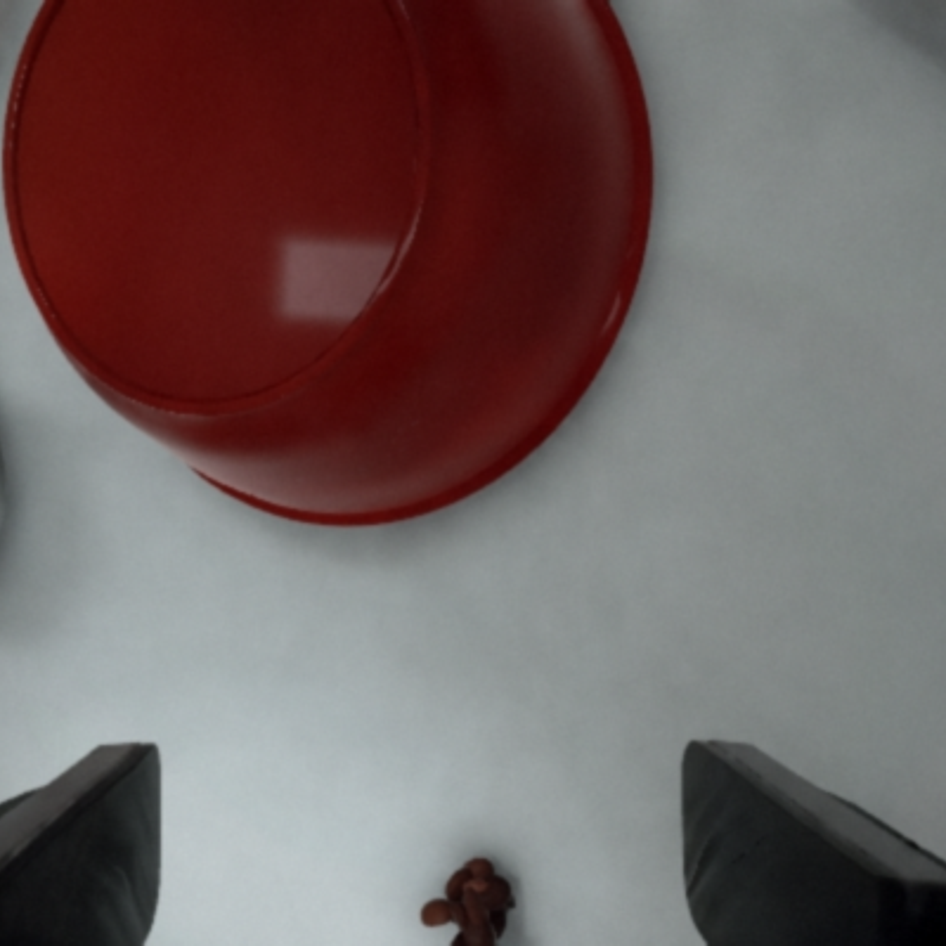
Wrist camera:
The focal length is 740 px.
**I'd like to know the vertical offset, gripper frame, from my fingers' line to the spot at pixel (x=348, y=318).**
7.4cm up

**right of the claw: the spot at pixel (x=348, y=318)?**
no

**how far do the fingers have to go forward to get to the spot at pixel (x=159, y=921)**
approx. 15.4cm

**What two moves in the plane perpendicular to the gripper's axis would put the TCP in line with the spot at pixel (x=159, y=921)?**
8.2cm left and 9.6cm down

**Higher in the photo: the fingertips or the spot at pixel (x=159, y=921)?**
the fingertips

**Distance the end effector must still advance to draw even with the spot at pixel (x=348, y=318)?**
approx. 3.6cm

